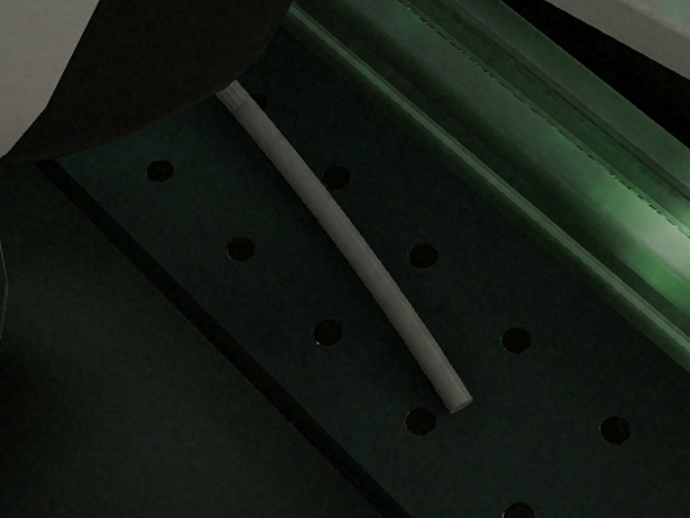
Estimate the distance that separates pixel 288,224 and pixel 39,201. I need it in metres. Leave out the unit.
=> 0.055
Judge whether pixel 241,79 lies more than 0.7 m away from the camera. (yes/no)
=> No
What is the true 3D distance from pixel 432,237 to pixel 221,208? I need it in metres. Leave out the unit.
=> 0.043
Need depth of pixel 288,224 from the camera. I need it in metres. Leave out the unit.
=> 0.317
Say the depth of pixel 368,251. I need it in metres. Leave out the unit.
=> 0.300
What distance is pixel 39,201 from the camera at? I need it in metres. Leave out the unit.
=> 0.332
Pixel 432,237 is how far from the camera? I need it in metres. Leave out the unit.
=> 0.316
